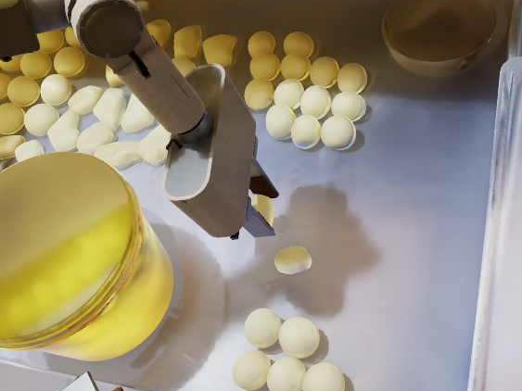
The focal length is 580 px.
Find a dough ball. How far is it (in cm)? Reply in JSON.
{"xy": [247, 378], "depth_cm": 61.7}
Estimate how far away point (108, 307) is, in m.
0.58
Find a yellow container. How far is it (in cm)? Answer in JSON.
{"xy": [88, 207], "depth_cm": 60.2}
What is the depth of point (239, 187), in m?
0.57
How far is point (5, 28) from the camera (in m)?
0.42
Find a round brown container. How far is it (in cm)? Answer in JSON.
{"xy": [415, 30], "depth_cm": 81.4}
